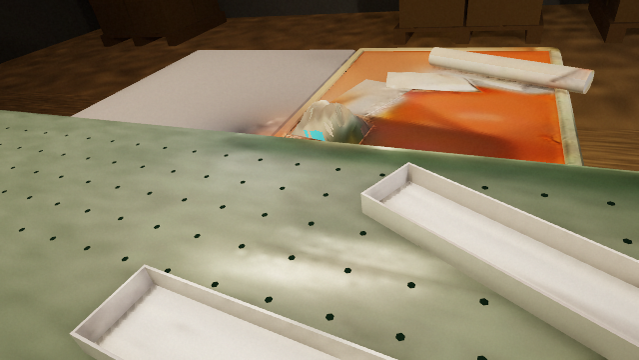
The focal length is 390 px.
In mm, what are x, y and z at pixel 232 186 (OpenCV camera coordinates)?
(-79, 6, 350)

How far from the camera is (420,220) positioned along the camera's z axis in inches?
11.01

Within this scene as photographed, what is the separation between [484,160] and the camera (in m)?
0.334

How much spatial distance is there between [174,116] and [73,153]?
184 millimetres

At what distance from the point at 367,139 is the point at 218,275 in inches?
10.70

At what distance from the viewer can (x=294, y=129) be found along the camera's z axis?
521 millimetres

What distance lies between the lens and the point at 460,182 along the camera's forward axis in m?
0.313

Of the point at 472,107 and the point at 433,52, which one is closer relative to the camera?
the point at 472,107

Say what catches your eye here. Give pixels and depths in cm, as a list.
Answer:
- long white box (414, 201): 29.8 cm
- white paper scrap (458, 86): 55.6 cm
- white paper roll (564, 82): 50.1 cm

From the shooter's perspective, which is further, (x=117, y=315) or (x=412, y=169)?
(x=412, y=169)

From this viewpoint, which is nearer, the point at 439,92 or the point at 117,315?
the point at 117,315

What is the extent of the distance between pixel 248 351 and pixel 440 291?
0.115 metres

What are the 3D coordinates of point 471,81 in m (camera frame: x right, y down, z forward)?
(0.226, -0.146, 0.578)

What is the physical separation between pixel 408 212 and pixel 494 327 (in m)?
0.101

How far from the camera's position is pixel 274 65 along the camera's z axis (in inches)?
29.79

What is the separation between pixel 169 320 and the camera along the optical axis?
235 millimetres

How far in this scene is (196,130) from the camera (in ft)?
1.500

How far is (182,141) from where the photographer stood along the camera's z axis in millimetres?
438
